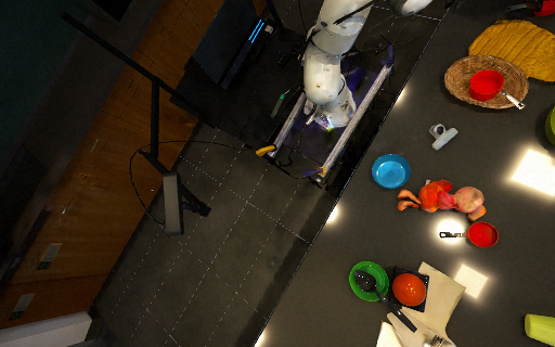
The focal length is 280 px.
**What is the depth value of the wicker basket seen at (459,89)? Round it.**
0.95m

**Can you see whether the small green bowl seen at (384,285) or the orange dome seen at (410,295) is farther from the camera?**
the small green bowl

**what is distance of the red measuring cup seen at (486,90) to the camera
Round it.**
0.91m

